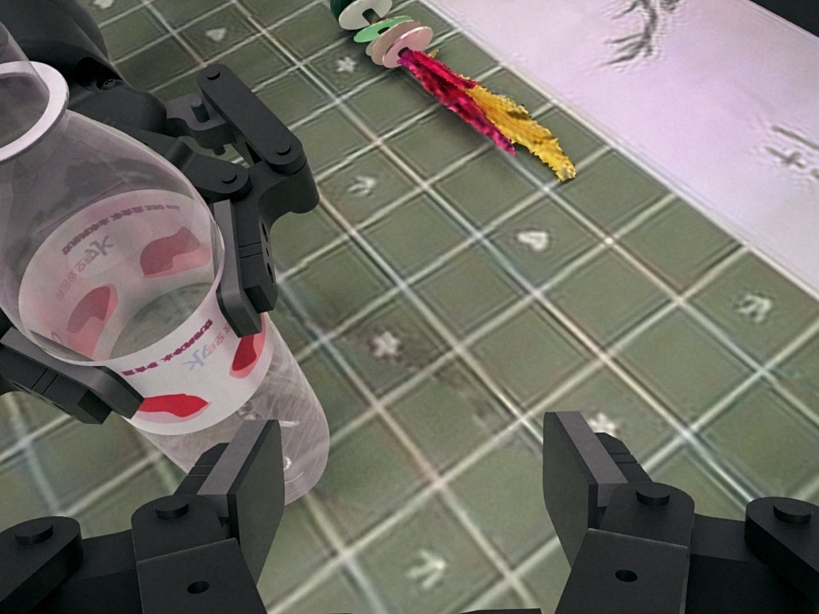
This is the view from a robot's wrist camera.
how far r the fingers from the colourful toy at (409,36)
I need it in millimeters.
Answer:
341 millimeters
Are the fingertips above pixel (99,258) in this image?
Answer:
no
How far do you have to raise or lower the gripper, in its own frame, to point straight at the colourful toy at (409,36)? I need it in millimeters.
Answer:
134 millimeters up
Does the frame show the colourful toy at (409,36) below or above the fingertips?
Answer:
above
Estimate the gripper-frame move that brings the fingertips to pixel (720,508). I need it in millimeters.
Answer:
129 millimeters to the right / 79 millimeters down / 128 millimeters forward
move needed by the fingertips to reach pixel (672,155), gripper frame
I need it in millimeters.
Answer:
146 millimeters to the right / 64 millimeters up / 263 millimeters forward
